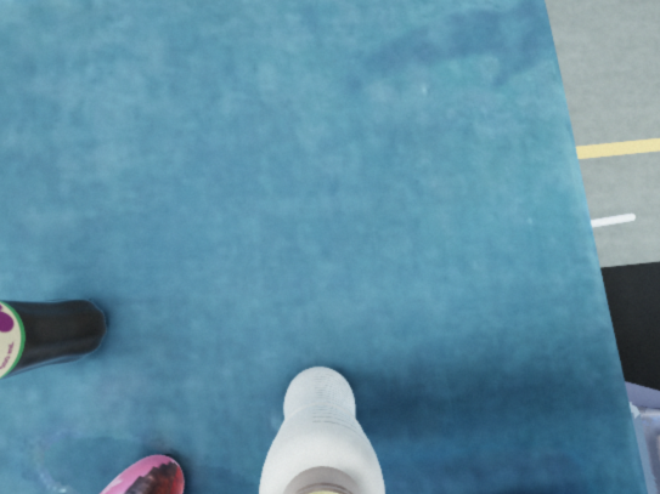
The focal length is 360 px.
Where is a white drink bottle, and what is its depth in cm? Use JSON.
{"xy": [317, 407], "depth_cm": 22.9}
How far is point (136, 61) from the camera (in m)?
0.390
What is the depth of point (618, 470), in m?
0.347
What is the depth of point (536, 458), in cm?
34.7
